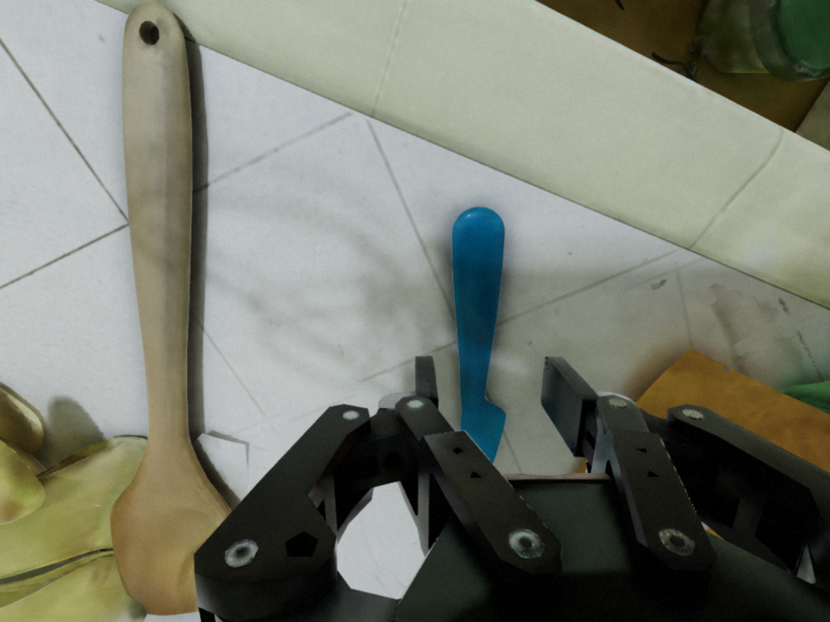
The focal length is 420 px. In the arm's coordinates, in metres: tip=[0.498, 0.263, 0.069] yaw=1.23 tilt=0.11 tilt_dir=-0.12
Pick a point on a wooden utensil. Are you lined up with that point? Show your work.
Wooden utensil: pixel (166, 474)
Going straight down, the gripper lands at: (473, 346)
Error right in the picture ≈ -0.148 m
Error up in the picture ≈ -0.063 m
Picture right, in the arm's axes = (cos(yaw), sin(yaw)) = (cos(1.23), sin(1.23)) = (0.334, 0.942)
Picture up, in the arm's axes = (-sin(yaw), cos(yaw)) = (-0.942, 0.334)
Move = error right × picture right + error up × picture up = -0.148 × (0.334, 0.942) + (-0.063) × (-0.942, 0.334) = (0.010, -0.160) m
Target = tip + move = (0.498, 0.263) + (0.010, -0.160) = (0.508, 0.103) m
Distance to move = √(0.010² + (-0.160)²) = 0.160 m
Lined up (within 0.02 m)? 0.160 ≥ 0.02, so no
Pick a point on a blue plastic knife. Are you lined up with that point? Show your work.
Blue plastic knife: pixel (470, 280)
Going straight down, the gripper lands at: (473, 346)
Error right in the picture ≈ -0.003 m
Error up in the picture ≈ 0.034 m
Picture right, in the arm's axes = (cos(yaw), sin(yaw)) = (cos(1.23), sin(1.23)) = (0.334, 0.942)
Picture up, in the arm's axes = (-sin(yaw), cos(yaw)) = (-0.942, 0.334)
Move = error right × picture right + error up × picture up = -0.003 × (0.334, 0.942) + 0.034 × (-0.942, 0.334) = (-0.033, 0.009) m
Target = tip + move = (0.498, 0.263) + (-0.033, 0.009) = (0.465, 0.272) m
Distance to move = √((-0.033)² + 0.009²) = 0.034 m
Lined up (within 0.02 m)? 0.034 ≥ 0.02, so no
